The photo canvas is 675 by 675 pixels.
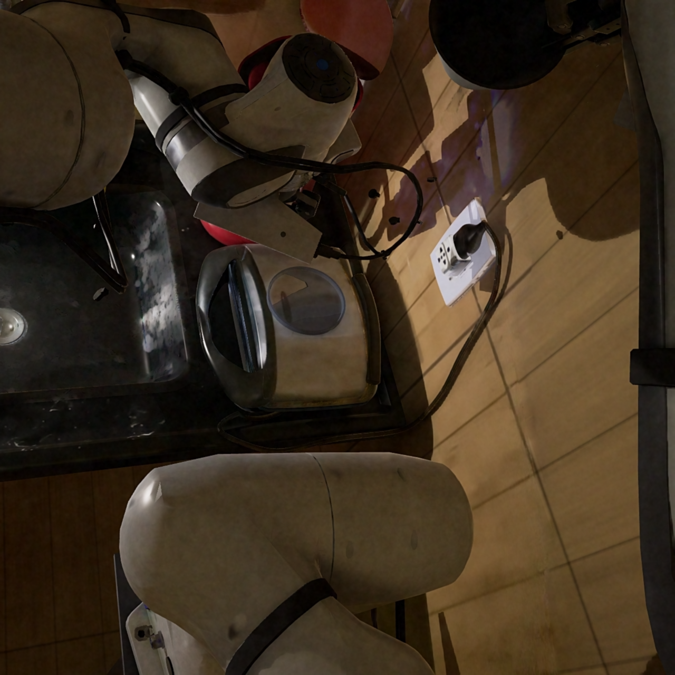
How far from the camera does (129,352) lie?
3.380 ft

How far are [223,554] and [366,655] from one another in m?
0.103

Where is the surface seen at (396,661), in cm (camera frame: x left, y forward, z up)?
(-3.3, 40.3, -18.2)

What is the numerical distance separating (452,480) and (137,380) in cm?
60.8

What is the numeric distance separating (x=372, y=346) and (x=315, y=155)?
1.007ft

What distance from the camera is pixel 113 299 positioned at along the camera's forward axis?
1.062 m

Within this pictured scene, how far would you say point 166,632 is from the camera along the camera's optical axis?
696 mm

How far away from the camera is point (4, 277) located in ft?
3.354

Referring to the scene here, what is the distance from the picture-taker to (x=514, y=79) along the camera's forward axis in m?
0.513

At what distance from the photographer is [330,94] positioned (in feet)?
1.996

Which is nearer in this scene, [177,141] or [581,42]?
[581,42]

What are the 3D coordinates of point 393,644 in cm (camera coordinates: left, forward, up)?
(-3.2, 41.2, -17.6)

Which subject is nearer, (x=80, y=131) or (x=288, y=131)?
(x=80, y=131)

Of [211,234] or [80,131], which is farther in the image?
[211,234]

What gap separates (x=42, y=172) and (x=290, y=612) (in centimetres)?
28.0

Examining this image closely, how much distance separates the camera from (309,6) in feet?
2.974

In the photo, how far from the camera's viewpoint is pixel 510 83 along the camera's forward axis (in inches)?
19.98
